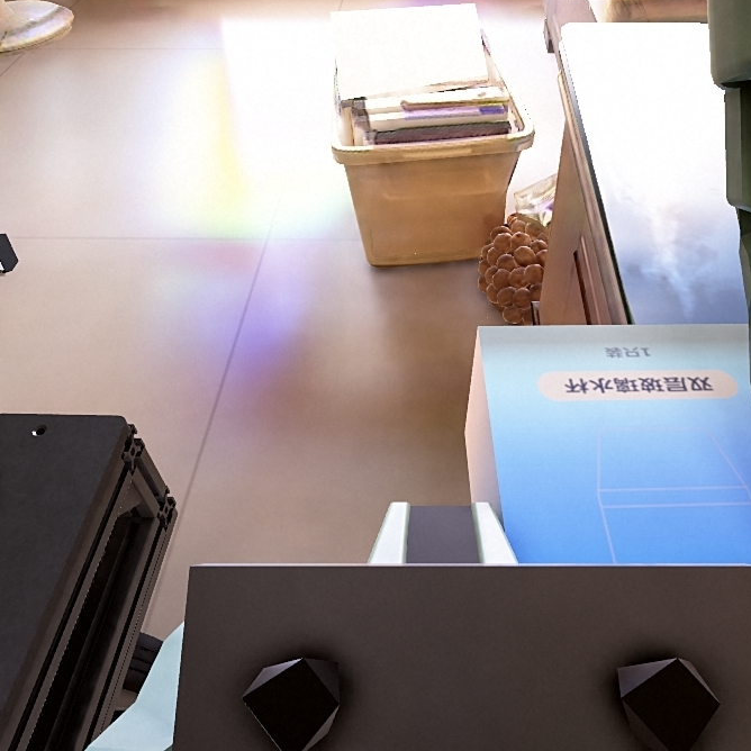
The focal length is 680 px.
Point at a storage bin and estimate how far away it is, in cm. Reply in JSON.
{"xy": [433, 70], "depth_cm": 108.7}
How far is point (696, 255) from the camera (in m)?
0.381
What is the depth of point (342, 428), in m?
0.929
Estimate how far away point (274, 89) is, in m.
1.632
